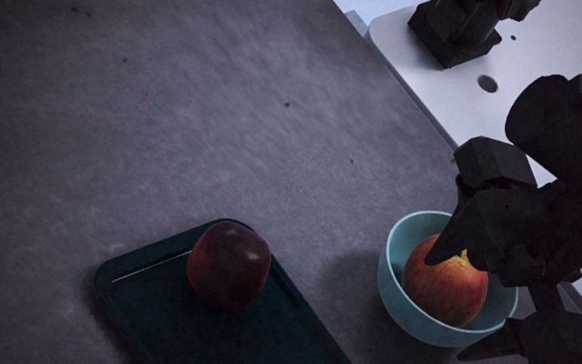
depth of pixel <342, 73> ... 1.82 m
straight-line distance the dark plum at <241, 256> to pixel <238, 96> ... 0.24 m
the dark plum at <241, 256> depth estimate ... 1.54 m
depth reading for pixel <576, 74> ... 1.95 m
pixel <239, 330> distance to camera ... 1.58 m
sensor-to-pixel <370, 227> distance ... 1.71 m
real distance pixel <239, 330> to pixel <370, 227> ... 0.19 m
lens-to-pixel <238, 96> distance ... 1.74 m
